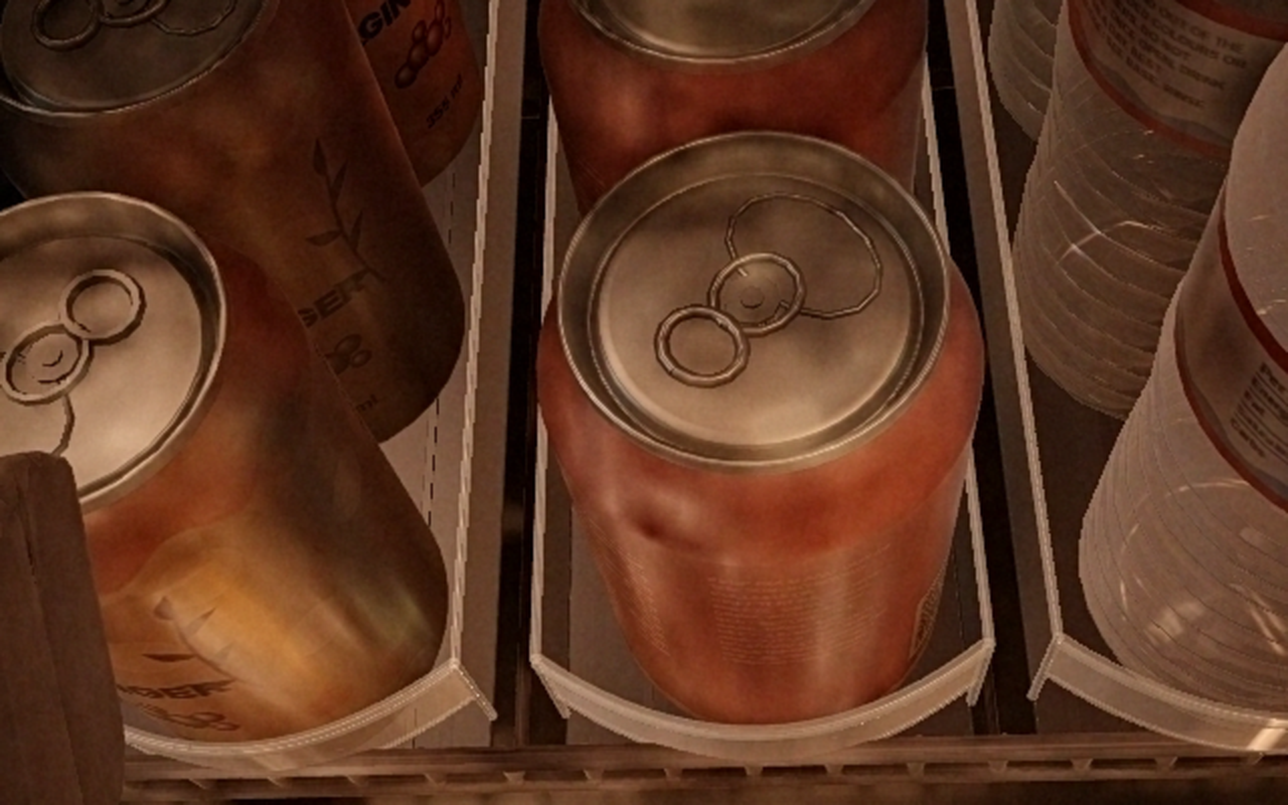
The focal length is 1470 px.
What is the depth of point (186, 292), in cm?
21.5
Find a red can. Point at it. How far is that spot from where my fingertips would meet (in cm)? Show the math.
Where the fingertips would meet: at (714, 548), depth ≈ 11.2 cm
Red can: at (705, 415), depth ≈ 19.6 cm
Forward = object depth - fingertip depth = 19.6 - 11.2 = 8.4 cm
Right of the fingertips ≈ 0.3 cm
Down from the fingertips ≈ -0.9 cm
Distance = √(forward² + right² + down²) = √(8.4² + 0.3² + (-0.9)²) = 8.5 cm
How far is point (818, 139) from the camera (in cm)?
21.0
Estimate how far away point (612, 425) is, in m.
0.194
